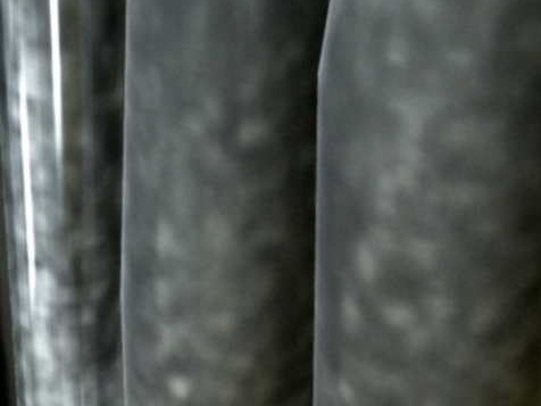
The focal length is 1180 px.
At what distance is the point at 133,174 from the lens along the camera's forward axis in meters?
0.085

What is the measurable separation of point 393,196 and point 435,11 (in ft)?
0.039

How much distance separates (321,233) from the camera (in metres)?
0.079

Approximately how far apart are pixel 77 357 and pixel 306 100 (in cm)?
3.8

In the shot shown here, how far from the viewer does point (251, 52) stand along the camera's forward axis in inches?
2.98

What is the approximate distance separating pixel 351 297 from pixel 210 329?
1.4cm

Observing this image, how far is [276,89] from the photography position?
0.078m

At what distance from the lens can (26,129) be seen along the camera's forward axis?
0.093 metres

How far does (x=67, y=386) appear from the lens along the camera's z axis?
0.108 meters

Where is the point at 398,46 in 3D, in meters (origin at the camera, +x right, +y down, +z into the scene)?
(0.007, -0.009, 0.067)

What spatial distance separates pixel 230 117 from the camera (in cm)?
7.8

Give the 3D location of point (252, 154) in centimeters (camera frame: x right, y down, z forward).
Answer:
(-0.1, -0.3, 8.0)

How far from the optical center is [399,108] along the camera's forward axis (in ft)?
0.223
